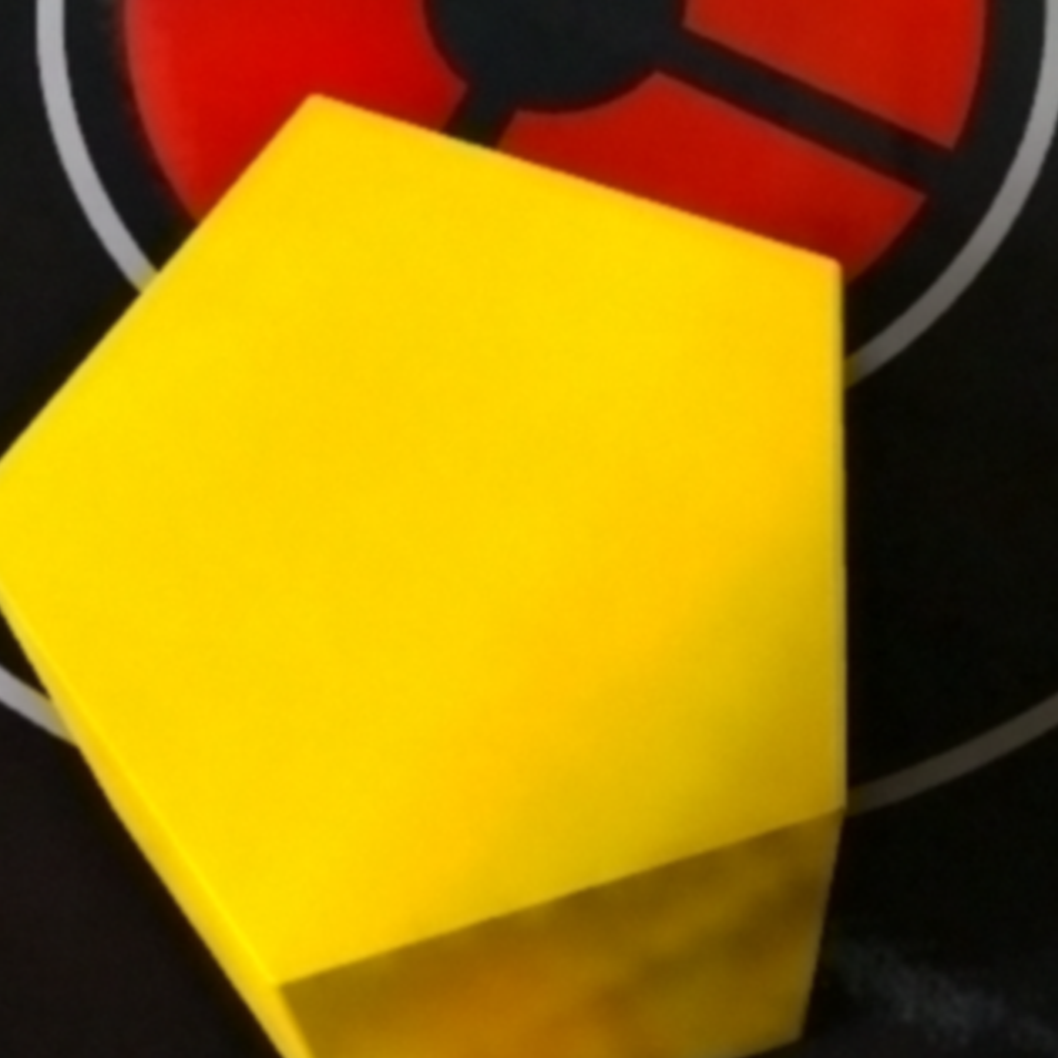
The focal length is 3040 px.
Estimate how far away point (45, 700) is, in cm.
16.9
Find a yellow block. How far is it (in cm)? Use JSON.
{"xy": [455, 784], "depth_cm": 12.5}
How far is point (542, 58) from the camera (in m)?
0.179
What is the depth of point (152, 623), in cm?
12.7
